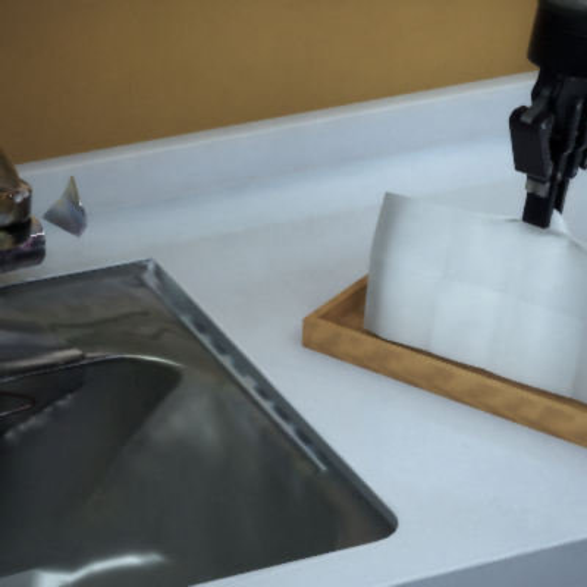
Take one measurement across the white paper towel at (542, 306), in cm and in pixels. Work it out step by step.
Real size ≈ 12.6 cm
Edges: (518, 381), (567, 230)
Size in the image = sqrt((567 - 518)^2 + (381 - 230)^2) = 159 px
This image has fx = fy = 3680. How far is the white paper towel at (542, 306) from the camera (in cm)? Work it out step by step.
Depth = focal length * real size / size in the image = 3680 * 12.6 / 159 = 291.6 cm
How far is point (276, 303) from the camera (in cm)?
295.3
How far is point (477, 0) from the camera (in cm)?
319.0
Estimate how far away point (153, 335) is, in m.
2.926
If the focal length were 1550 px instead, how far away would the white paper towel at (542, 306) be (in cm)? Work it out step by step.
Depth = focal length * real size / size in the image = 1550 * 12.6 / 159 = 122.8 cm
